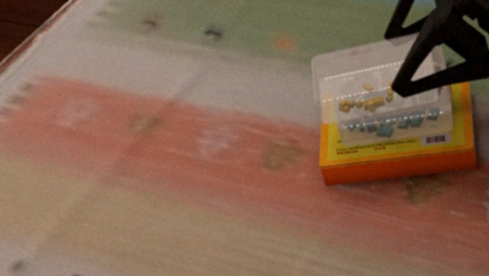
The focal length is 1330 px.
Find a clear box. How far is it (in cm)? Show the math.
Position in the image: (419, 127)
Opposite edges: (339, 136), (452, 117)
Apparent span = sqrt((452 - 339)**2 + (136 - 117)**2) = 115 px
True span ~ 9.3 cm
Depth = focal length * true span / apparent span = 1330 * 9.3 / 115 = 107.6 cm
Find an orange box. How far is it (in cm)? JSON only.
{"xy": [367, 156], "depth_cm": 110.0}
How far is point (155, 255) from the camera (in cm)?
111.0
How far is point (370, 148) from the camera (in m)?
1.11
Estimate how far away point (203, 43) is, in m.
1.33
